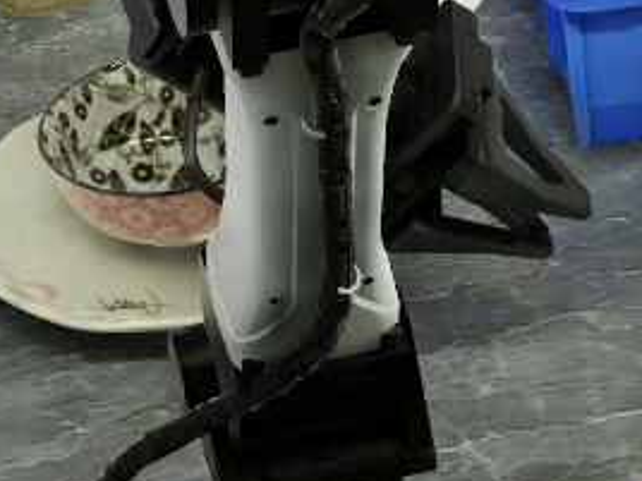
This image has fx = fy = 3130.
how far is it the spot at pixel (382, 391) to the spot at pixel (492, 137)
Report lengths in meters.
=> 0.15
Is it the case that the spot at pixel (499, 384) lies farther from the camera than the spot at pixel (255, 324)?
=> yes
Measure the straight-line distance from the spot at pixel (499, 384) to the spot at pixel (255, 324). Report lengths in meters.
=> 0.26
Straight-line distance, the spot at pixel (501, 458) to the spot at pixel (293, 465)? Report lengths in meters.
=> 0.16
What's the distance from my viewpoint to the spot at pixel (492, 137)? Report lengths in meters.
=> 1.26
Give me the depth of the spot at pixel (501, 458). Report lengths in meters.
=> 1.31
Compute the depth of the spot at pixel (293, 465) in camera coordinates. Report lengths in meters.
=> 1.17
